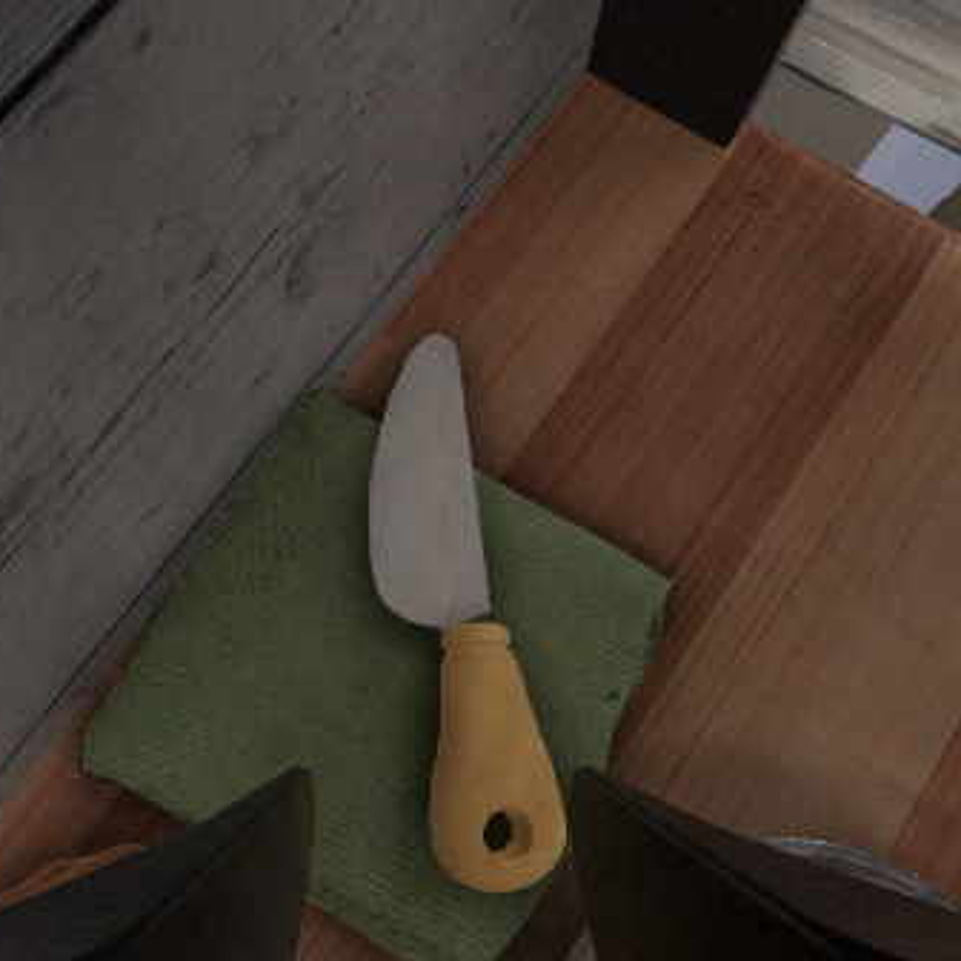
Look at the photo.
Measured at the fingertips, my distance to the toy knife at pixel (x=416, y=582) is 6 cm.
The Euclidean distance from the gripper fingertips to the point at (x=396, y=696) is 6 cm.
Measured sideways from the fingers, the position of the point at (x=84, y=739) is 8 cm to the left.
The remaining forward travel before the fingers are even with the point at (x=84, y=739) is 4 cm.
